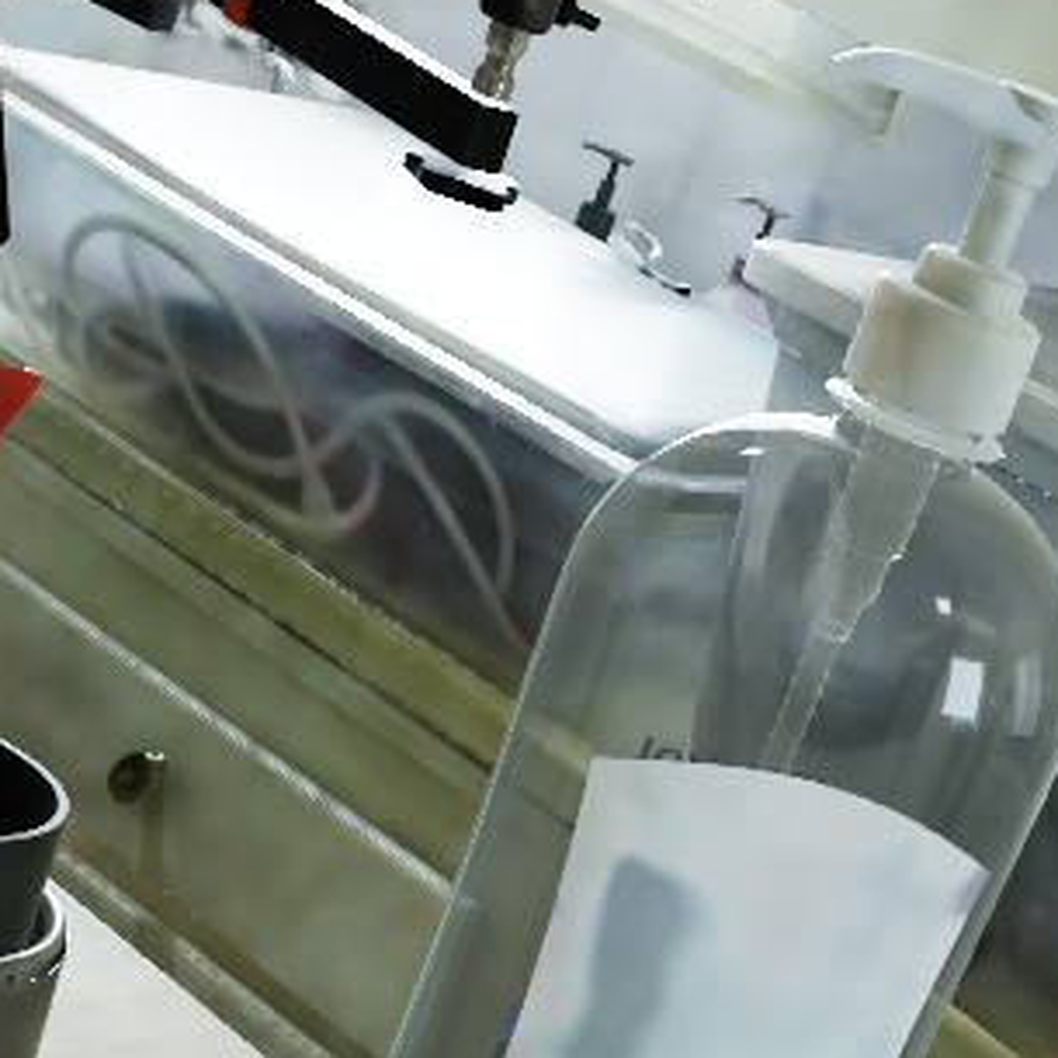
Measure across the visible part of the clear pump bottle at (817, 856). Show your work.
Physical size: about 9.6 cm
Opposite edges: (503, 743), (988, 918)
Size in the image = sqrt((988 - 503)^2 + (918 - 743)^2) = 516 px
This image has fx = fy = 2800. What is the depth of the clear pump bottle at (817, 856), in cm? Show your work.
Distance = focal length * physical size / size in the image = 2800 * 9.6 / 516 = 52.1 cm
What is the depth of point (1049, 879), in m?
1.210
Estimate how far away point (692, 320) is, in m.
1.586
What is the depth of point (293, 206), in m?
1.477
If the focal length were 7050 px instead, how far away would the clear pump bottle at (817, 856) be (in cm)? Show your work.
Distance = focal length * physical size / size in the image = 7050 * 9.6 / 516 = 131.2 cm
